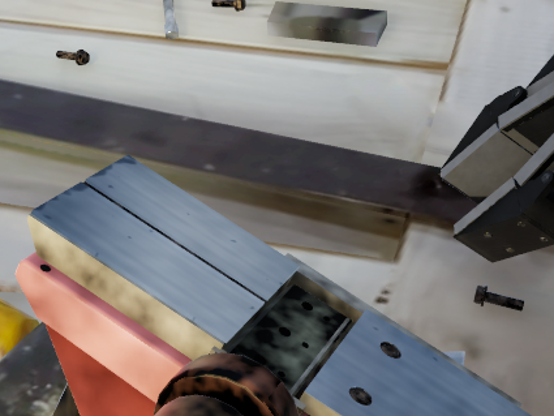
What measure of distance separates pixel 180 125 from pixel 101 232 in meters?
0.291

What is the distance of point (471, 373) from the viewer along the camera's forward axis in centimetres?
46.8

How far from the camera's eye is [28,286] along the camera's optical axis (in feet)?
1.397

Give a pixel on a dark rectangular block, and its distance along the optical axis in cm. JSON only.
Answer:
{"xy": [361, 24], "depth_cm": 79.2}

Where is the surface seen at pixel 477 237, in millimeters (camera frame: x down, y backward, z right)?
(13, -527, 89)

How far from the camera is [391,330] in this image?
0.463 m

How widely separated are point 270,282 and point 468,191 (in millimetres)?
151

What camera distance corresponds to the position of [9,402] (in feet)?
1.668

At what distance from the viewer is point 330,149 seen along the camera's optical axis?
69.0cm

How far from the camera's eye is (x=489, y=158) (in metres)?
0.553

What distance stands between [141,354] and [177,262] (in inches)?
1.49

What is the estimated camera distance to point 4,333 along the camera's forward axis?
0.543m

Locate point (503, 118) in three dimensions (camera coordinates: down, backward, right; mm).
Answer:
(-41, -543, 104)

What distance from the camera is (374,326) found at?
46.0 centimetres
